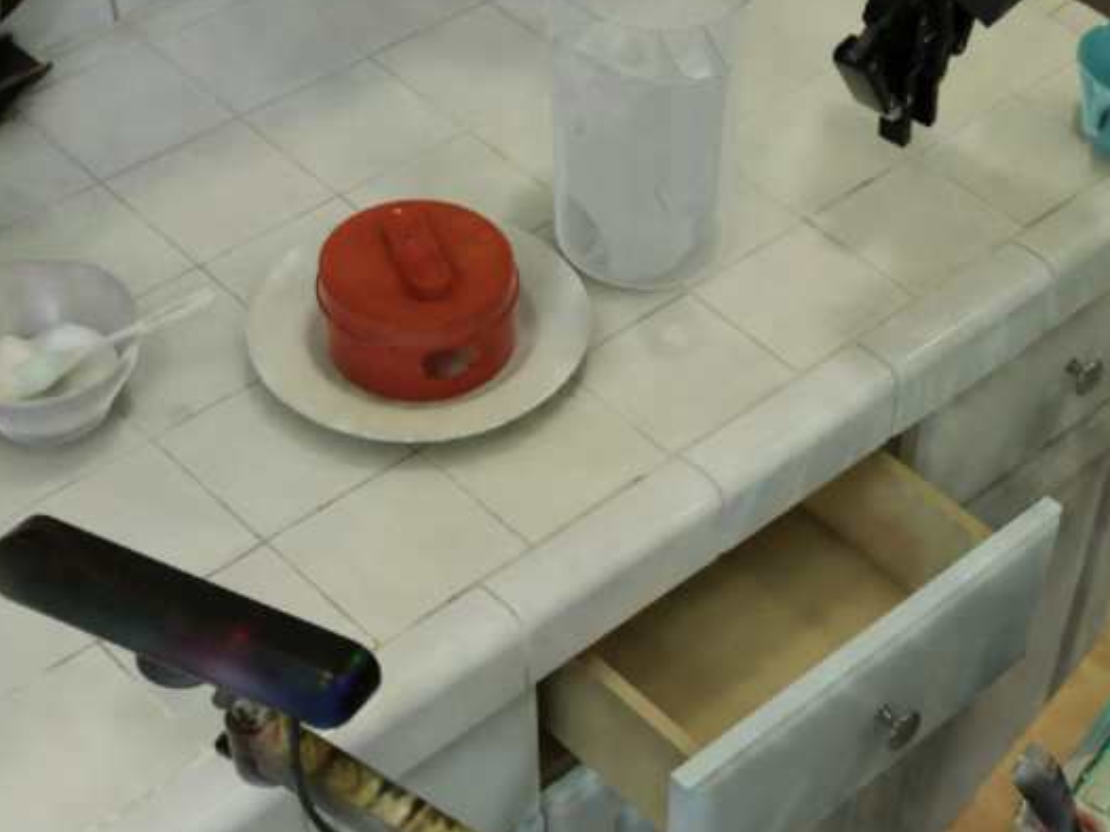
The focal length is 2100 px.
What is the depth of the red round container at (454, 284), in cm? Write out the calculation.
Actual size ≈ 11.8 cm
Edge pixels: (319, 299), (517, 299)
Size in the image = 517 - 319 = 198 px
Distance from the camera = focal length * actual size / size in the image = 2100 * 11.8 / 198 = 125.2 cm
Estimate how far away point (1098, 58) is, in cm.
150.8
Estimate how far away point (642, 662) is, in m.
1.411
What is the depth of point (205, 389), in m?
1.285
